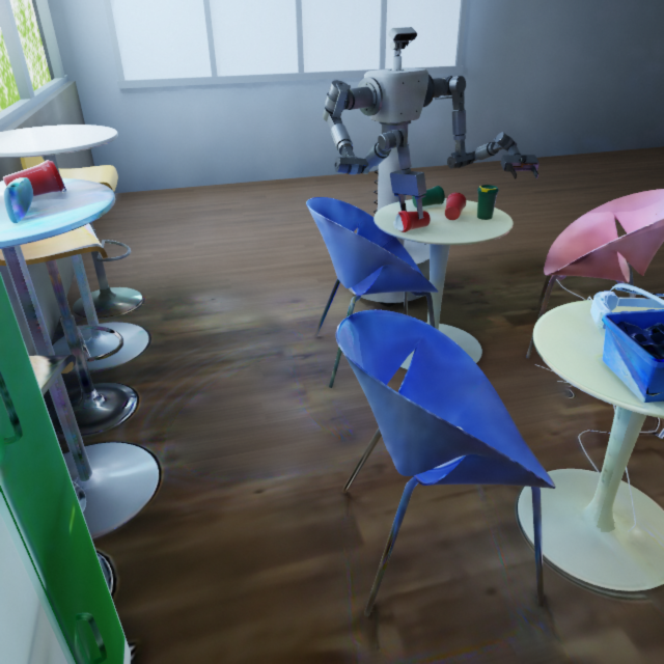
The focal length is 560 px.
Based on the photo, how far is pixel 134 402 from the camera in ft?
8.02

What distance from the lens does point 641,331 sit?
4.589 ft

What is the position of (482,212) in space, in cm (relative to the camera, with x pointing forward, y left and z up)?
(242.1, -65.6, 52.1)

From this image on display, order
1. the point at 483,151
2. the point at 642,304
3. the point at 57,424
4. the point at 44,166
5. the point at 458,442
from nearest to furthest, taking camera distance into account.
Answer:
the point at 458,442 → the point at 44,166 → the point at 642,304 → the point at 57,424 → the point at 483,151

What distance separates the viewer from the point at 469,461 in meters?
1.32

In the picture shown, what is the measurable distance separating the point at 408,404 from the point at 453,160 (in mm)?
2212

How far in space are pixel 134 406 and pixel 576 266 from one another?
2.01 metres

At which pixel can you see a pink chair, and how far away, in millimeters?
(591, 252), 2346 millimeters

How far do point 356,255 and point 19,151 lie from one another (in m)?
1.35

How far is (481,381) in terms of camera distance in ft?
5.91

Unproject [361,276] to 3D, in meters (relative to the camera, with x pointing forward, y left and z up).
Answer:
(2.313, -0.123, 0.230)

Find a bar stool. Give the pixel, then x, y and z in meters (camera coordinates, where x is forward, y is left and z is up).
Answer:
(91, 413), at (2.347, 1.012, -0.343)

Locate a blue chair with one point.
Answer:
(443, 458)

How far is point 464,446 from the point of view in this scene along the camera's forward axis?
4.147 ft

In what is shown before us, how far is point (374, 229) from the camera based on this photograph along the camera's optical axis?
2737 mm

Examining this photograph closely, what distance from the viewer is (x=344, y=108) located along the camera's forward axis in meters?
2.65

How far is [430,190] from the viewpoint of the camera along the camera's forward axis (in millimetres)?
2579

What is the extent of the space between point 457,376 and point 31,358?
3.999 feet

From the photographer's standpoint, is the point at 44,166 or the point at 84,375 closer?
the point at 44,166

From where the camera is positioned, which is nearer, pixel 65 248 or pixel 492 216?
pixel 65 248
